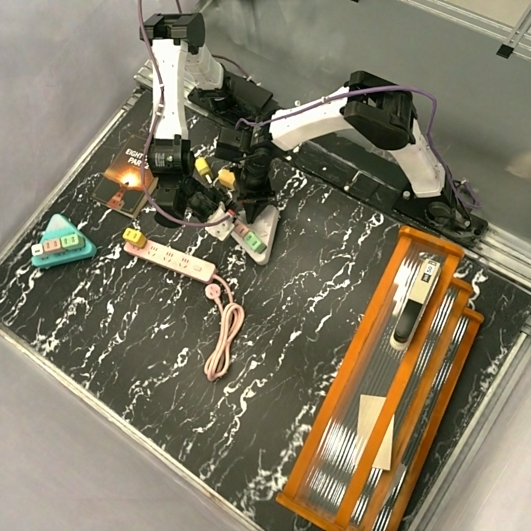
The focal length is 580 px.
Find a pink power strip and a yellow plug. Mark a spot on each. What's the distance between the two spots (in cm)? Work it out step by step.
Pink power strip: at (169, 261), depth ≈ 134.9 cm
Yellow plug: at (131, 235), depth ≈ 133.7 cm
Offset across the image ≈ 10.4 cm
Depth offset = 134.9 - 133.7 = 1.2 cm
Distance = sqrt(offset across the image^2 + depth offset^2) = sqrt(10.4^2 + 1.2^2) = 10.5 cm
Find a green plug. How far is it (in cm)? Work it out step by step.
Location: (71, 241)
Edges: (61, 245), (85, 239)
Span in the image = sqrt((85 - 61)^2 + (245 - 239)^2) = 25 px
True span ≈ 5.8 cm
Depth = focal length * true span / span in the image = 580 * 5.8 / 25 = 134.6 cm
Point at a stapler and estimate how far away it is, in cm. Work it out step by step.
Location: (401, 333)
Edges: (396, 349), (434, 261)
Span in the image = sqrt((434 - 396)^2 + (349 - 261)^2) = 96 px
True span ≈ 15.6 cm
Depth = focal length * true span / span in the image = 580 * 15.6 / 96 = 94.2 cm
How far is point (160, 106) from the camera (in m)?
1.07
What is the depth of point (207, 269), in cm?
132.8
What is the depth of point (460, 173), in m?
1.35
